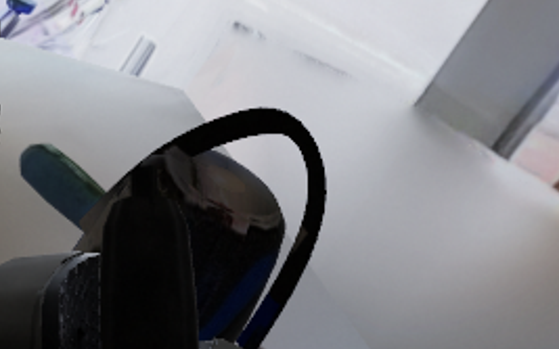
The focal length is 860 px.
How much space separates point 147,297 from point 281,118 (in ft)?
0.74

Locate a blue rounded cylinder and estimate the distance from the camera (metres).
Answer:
[212, 199], 0.368 metres

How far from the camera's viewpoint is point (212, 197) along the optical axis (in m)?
0.37

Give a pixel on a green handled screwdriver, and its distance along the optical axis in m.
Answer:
(42,166), 0.518 m

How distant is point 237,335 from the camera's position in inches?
15.84

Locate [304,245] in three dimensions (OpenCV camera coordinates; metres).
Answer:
(0.010, 0.031, 0.380)

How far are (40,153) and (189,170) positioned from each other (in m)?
0.18

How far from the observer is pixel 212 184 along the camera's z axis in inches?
14.87

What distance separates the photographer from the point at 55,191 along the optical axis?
20.30 inches

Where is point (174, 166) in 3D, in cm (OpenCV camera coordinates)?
(-4.6, -0.4, 37.6)

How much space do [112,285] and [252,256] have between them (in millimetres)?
215

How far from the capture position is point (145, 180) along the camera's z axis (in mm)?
168

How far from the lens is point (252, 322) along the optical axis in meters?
0.39

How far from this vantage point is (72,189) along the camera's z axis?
1.689ft

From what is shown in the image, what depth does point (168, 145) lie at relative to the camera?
0.38m
